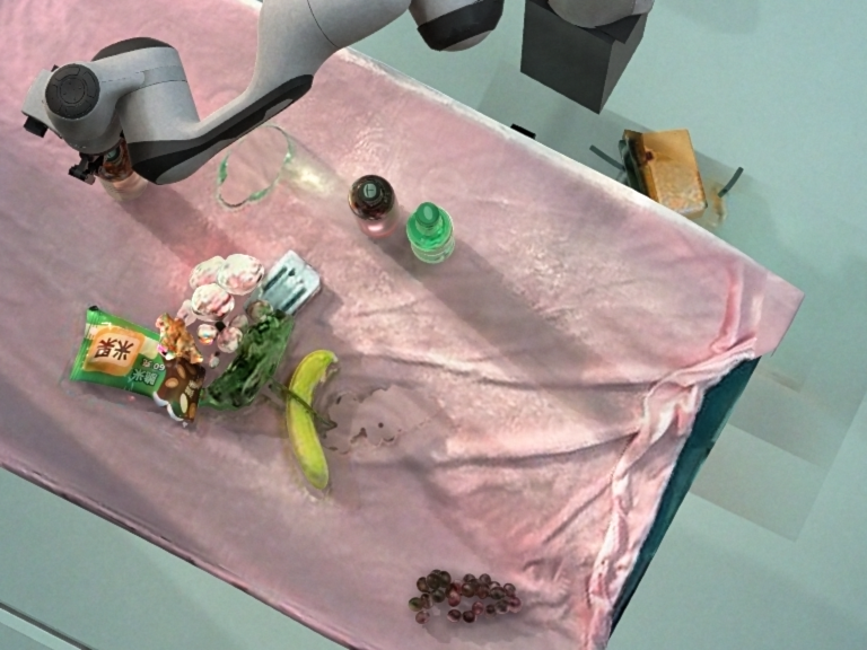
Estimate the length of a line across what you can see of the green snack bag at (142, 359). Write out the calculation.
True size ≈ 8.8 cm
Endpoints: (130, 391), (153, 331)
Apparent size = √((153 - 130)² + (391 - 331)²) = 64 px
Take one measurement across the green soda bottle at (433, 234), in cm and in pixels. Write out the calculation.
True size ≈ 6.2 cm
Endpoints: (408, 238), (453, 231)
Apparent size = √((453 - 408)² + (238 - 231)²) = 46 px
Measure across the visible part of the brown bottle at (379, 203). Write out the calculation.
True size ≈ 6.4 cm
Endpoints: (352, 213), (397, 198)
Apparent size = √((397 - 352)² + (213 - 198)²) = 47 px
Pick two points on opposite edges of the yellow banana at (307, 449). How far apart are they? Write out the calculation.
True size ≈ 13.2 cm
Endpoints: (293, 397), (319, 489)
Apparent size = √((319 - 293)² + (489 - 397)²) = 96 px
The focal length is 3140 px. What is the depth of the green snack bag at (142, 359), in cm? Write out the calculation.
Distance = focal length × true size / apparent size = 3140 × 8.8 / 64 = 431.8 cm
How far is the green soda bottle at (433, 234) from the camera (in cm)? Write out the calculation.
Distance = focal length × true size / apparent size = 3140 × 6.2 / 46 = 423.2 cm
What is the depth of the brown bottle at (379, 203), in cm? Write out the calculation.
Distance = focal length × true size / apparent size = 3140 × 6.4 / 47 = 427.6 cm
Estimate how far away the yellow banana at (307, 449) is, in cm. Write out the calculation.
Distance = focal length × true size / apparent size = 3140 × 13.2 / 96 = 431.8 cm
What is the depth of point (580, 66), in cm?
463.3
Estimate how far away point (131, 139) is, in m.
3.903
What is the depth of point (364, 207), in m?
4.225
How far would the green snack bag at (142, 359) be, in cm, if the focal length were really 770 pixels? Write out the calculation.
Distance = focal length × true size / apparent size = 770 × 8.8 / 64 = 105.9 cm
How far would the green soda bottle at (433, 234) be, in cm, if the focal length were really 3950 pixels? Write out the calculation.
Distance = focal length × true size / apparent size = 3950 × 6.2 / 46 = 532.4 cm
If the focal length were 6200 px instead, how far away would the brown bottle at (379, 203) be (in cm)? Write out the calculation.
Distance = focal length × true size / apparent size = 6200 × 6.4 / 47 = 844.3 cm
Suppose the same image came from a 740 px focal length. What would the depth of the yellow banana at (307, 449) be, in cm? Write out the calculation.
Distance = focal length × true size / apparent size = 740 × 13.2 / 96 = 101.8 cm
